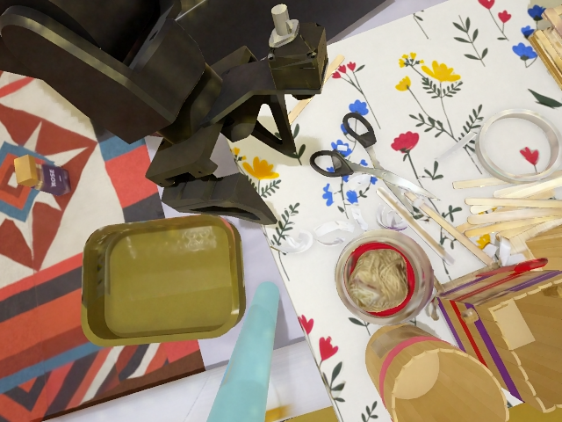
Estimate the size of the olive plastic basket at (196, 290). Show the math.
Actual span ~ 25.3 cm
Edge pixels: (81, 286), (243, 273)
Span in the image = sqrt((243 - 81)**2 + (286 - 273)**2) = 163 px
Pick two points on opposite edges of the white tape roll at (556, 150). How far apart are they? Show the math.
Actual span ~ 7.6 cm
Edge pixels: (493, 175), (512, 109)
Span in the image = sqrt((512 - 493)**2 + (175 - 109)**2) = 69 px
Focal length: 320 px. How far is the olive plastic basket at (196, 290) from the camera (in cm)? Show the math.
Depth = focal length * actual span / span in the image = 320 * 25.3 / 163 = 49.7 cm
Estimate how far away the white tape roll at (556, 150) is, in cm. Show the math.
Depth = focal length * actual span / span in the image = 320 * 7.6 / 69 = 35.2 cm
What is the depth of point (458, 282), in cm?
31.6
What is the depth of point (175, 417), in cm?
41.9
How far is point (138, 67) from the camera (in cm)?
16.4
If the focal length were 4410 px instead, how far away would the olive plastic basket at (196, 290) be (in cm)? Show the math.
Depth = focal length * actual span / span in the image = 4410 * 25.3 / 163 = 684.5 cm
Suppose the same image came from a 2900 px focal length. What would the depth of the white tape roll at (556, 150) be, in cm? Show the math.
Depth = focal length * actual span / span in the image = 2900 * 7.6 / 69 = 319.4 cm
